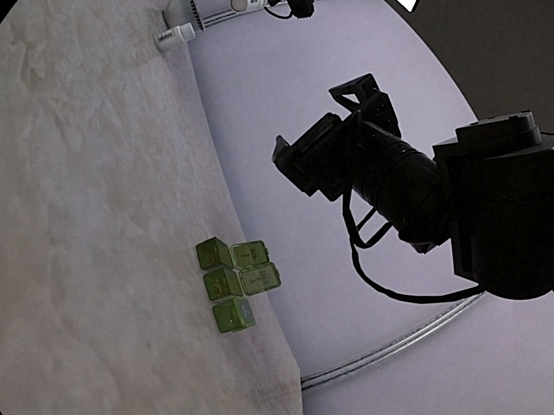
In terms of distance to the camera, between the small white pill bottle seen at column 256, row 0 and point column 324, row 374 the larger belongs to point column 324, row 374.
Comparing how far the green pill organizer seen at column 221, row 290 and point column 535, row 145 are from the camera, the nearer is point column 535, row 145.
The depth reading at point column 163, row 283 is 137 mm.
